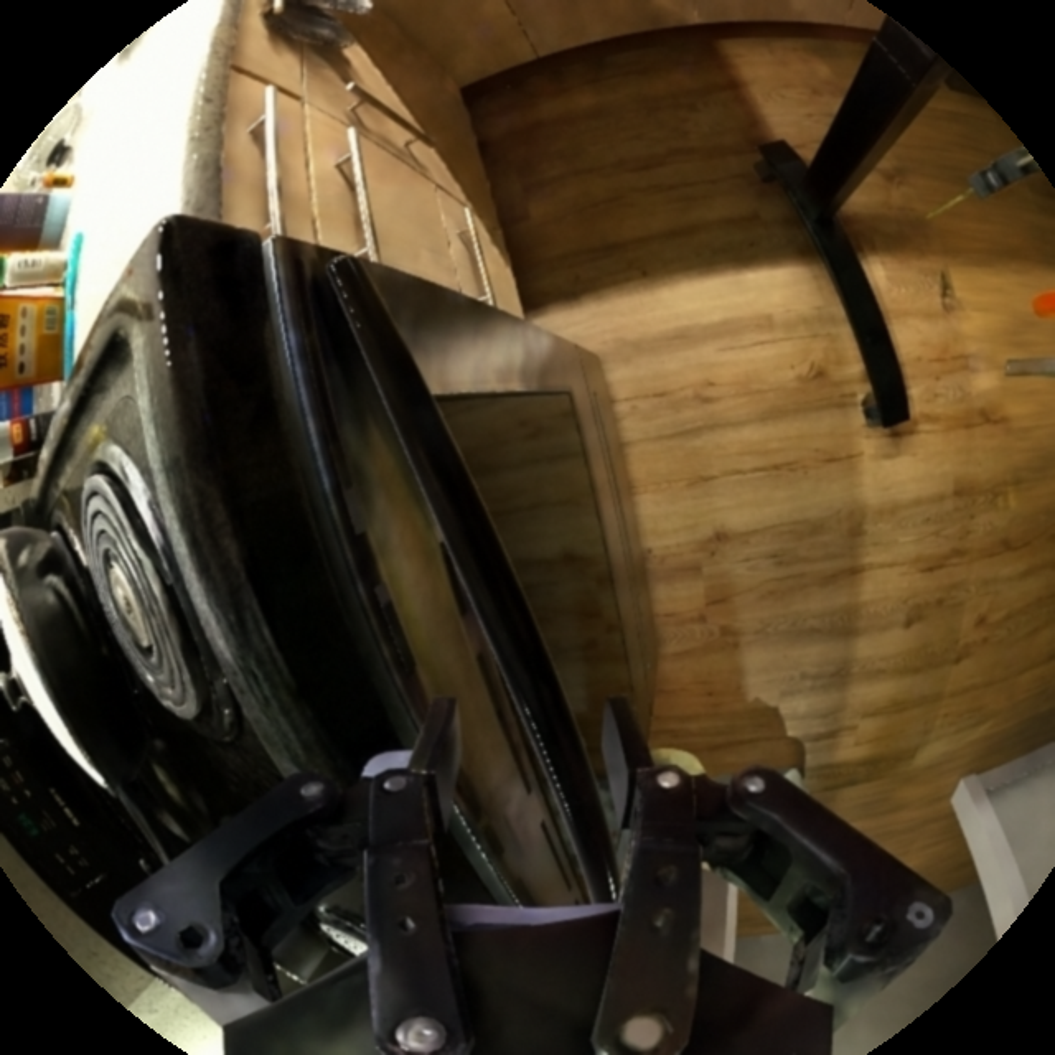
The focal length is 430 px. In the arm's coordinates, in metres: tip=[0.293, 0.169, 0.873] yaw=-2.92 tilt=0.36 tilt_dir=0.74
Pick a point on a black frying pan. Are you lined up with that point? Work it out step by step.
Black frying pan: at (60, 609)
Going straight down, the gripper lands at: (653, 438)
Offset right in the image ≈ -0.336 m
Offset up in the image ≈ -0.014 m
Image right, in the arm's axes = (cos(yaw), sin(yaw)) = (cos(-2.92), sin(-2.92)) = (-0.976, -0.220)
Image up, in the arm's axes = (-sin(yaw), cos(yaw)) = (0.220, -0.976)
Move = offset right * image right + offset up * image up = -0.336 * (-0.976, -0.220) + (-0.014) * (0.220, -0.976) = (0.325, 0.088) m
New position = tip + move = (0.293, 0.169) + (0.325, 0.088) = (0.618, 0.257) m
Length of the move = sqrt(0.325^2 + 0.088^2) = 0.337 m
Lined up (within 0.02 m)? 0.337 >= 0.02, so no
